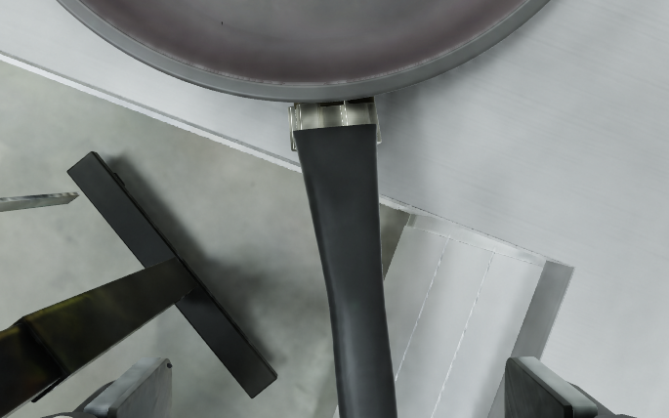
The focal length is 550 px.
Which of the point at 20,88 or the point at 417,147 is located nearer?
the point at 417,147

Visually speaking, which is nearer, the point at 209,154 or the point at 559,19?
the point at 559,19

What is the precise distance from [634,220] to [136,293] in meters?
0.726

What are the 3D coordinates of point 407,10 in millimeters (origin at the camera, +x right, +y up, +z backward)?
(40, 108, -300)

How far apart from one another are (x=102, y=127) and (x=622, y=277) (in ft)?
3.777

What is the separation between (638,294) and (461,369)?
0.234 metres

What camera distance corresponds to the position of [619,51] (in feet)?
1.007

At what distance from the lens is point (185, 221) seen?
1.223 metres

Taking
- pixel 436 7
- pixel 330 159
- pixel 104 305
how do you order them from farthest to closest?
pixel 104 305 → pixel 436 7 → pixel 330 159

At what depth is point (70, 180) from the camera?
3.992ft

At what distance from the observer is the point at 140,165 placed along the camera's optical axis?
1219 mm

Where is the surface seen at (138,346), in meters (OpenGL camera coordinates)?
(-0.436, -0.304, -1.226)

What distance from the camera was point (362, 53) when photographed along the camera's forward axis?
0.967ft

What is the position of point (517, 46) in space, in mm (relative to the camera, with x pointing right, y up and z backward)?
(101, 90, -306)

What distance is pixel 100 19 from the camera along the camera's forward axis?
9.52 inches

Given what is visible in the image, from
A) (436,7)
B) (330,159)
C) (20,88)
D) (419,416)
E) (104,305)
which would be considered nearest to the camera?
(330,159)

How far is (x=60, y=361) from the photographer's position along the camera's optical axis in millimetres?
567

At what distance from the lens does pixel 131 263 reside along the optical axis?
1.222 m

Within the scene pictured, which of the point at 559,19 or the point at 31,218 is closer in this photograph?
the point at 559,19

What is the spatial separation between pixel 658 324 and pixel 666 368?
2.5 cm

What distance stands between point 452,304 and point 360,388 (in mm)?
412

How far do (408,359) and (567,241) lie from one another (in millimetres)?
440

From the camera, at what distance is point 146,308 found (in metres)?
0.842
